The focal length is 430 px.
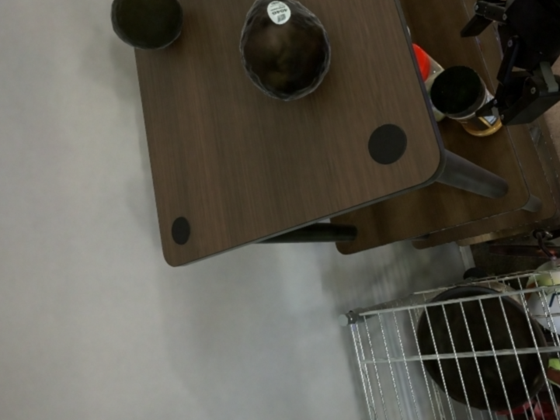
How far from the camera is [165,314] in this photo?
56.5 cm

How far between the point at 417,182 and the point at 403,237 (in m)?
0.383

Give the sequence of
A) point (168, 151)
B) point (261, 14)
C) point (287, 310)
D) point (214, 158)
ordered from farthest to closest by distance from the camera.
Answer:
1. point (287, 310)
2. point (168, 151)
3. point (214, 158)
4. point (261, 14)

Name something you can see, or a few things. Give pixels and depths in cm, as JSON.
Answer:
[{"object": "dark avocado", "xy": [290, 64], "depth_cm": 28.8}]

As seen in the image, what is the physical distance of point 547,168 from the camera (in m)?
1.142

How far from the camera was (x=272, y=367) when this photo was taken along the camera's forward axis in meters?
0.685

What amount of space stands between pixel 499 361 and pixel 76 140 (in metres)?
0.913

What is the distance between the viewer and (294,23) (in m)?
0.285

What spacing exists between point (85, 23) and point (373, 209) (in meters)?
0.500

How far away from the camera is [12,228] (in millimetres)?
455

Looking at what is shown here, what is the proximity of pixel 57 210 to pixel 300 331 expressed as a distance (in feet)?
1.470

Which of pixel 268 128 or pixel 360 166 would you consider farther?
pixel 268 128

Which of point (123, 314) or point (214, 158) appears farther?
point (123, 314)

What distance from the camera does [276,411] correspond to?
66.5 cm

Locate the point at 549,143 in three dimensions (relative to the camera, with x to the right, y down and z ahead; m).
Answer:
(0.902, -0.224, 1.443)

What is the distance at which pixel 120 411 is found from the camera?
0.487 meters

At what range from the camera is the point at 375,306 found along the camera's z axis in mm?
882

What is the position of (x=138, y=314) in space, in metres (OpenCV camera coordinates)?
(-0.176, 0.130, 0.537)
